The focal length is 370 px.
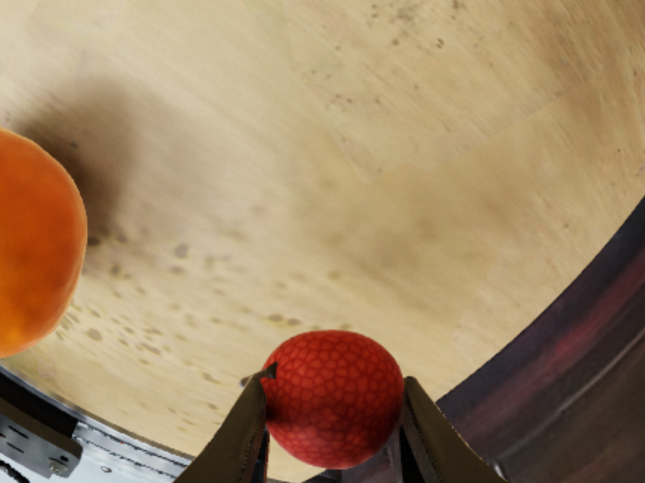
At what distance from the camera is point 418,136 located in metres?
0.116

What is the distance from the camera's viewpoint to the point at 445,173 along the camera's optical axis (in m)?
0.125

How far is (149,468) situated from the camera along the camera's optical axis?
23.2 centimetres

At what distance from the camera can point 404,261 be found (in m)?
0.143

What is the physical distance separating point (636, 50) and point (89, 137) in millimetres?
224

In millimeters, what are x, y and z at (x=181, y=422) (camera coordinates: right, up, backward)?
(-84, -110, -191)

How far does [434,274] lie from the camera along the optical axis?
0.148 meters

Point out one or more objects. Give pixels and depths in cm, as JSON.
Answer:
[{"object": "small red fruit", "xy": [351, 397], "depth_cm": 7.7}]

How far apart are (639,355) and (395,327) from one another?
0.497 ft

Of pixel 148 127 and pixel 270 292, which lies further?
pixel 270 292

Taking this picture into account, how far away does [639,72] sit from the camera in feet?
0.353

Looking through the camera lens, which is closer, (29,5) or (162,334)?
(29,5)

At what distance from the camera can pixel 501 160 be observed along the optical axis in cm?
12.4

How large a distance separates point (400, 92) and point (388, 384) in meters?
0.086

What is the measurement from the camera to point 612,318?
0.574 ft

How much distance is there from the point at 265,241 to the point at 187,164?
3.9 cm

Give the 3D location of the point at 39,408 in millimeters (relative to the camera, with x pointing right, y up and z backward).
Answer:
(-185, -116, -174)

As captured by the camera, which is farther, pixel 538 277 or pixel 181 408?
pixel 181 408
